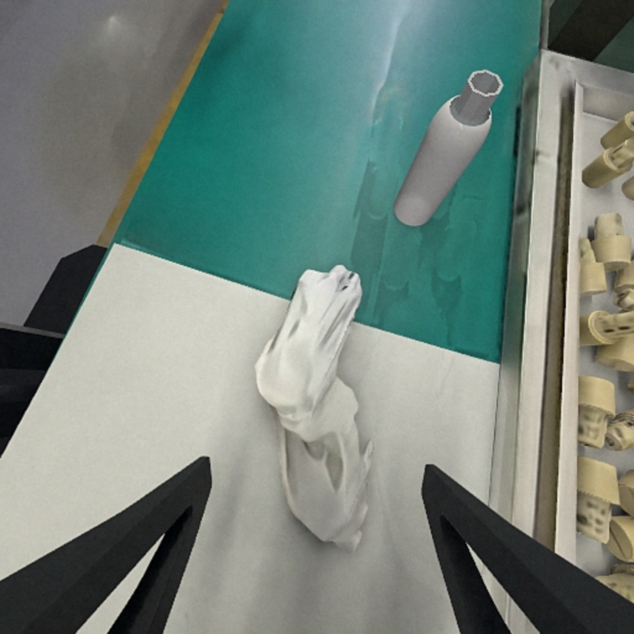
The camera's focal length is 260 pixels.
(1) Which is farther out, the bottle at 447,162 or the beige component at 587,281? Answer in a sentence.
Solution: That would be the beige component.
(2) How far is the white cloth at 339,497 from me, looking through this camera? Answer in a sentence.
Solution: It's about 5.5 inches away.
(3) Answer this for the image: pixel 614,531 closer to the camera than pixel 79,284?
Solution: Yes
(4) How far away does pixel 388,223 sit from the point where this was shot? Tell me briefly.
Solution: Estimated at 8.1 inches.
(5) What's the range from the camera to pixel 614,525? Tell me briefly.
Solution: Close to 5.8 inches.
